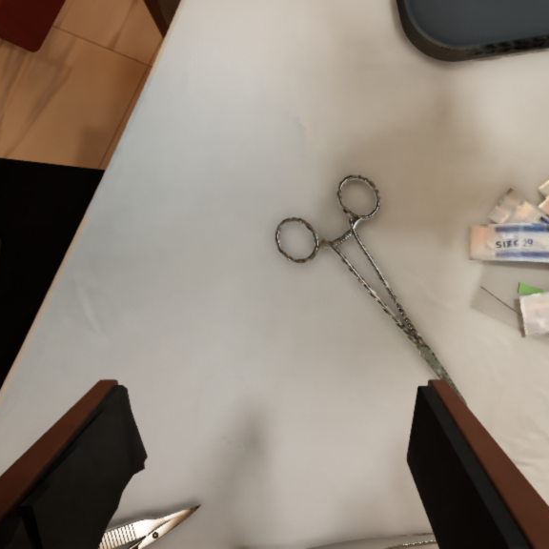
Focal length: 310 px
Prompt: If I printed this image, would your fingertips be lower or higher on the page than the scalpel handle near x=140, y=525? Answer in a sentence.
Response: In the image, the fingertips appear higher than the scalpel handle near x=140, y=525.

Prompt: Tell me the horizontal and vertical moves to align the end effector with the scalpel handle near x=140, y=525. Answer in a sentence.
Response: 9 centimetres left and 14 centimetres down should do it.

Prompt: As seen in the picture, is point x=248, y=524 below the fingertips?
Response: Yes.

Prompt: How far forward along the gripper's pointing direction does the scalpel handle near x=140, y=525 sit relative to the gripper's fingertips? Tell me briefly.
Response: Approximately 6 centimetres.

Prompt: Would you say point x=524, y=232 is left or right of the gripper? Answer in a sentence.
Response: I'm going with right.

